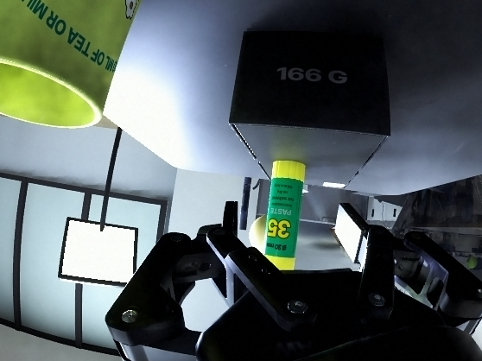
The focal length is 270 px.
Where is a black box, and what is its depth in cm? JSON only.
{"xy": [331, 92], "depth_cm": 15.5}
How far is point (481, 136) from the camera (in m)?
0.24
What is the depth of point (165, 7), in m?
0.15
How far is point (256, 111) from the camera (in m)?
0.16
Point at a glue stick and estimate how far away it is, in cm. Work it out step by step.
Location: (287, 223)
Edges: (278, 256), (290, 160)
Size in pixels = √((290 − 278)² + (256 − 160)²) = 97 px
Physical size ≈ 8.4 cm
Distance = focal length × physical size ÷ size in pixels = 270 × 8.4 ÷ 97 = 23.4 cm
